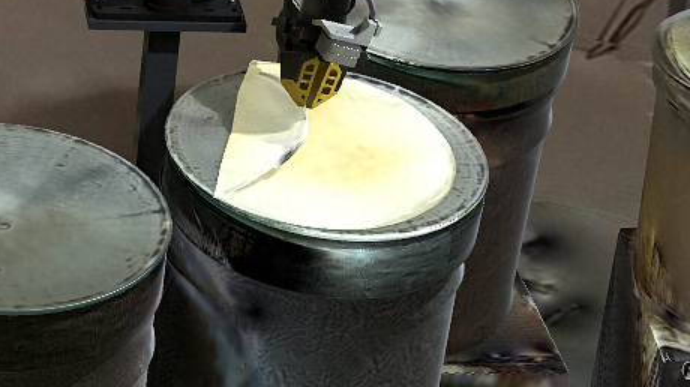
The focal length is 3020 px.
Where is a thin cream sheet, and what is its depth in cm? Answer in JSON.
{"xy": [389, 164], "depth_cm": 355.6}
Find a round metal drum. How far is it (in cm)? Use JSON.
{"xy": [47, 248], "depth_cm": 330.4}
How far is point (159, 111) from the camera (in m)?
4.049
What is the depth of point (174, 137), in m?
3.540
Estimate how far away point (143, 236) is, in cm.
333.6
